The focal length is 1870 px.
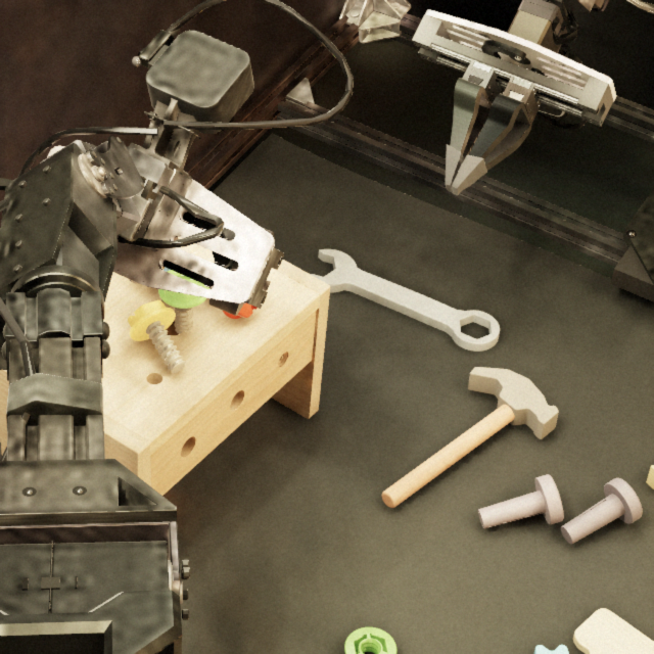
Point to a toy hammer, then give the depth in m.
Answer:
(512,410), 1.380 m

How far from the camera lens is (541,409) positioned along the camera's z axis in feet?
4.520

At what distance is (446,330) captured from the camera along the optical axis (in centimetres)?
145.7

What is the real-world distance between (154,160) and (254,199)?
0.518 metres

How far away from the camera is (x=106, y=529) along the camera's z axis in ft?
2.456

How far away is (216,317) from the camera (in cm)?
127.0

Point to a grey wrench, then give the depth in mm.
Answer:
(440,313), 1461 mm

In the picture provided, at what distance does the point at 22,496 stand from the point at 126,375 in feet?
1.564

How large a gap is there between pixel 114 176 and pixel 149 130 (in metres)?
0.066

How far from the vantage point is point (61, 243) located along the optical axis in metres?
0.896

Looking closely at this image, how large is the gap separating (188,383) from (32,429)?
16.53 inches

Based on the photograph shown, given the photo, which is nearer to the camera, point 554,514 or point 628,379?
point 554,514

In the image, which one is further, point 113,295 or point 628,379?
point 628,379

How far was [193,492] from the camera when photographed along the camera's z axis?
1325 mm

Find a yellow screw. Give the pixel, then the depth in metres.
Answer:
(152,315), 1.222 metres

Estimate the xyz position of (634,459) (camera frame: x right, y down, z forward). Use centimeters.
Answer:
(22.6, 9.7, 137.7)

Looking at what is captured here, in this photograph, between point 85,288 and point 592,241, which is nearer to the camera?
point 85,288

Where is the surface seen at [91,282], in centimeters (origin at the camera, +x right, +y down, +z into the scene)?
(-11.1, -2.1, 88.3)

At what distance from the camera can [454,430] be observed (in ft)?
4.543

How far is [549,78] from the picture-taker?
1.351 metres
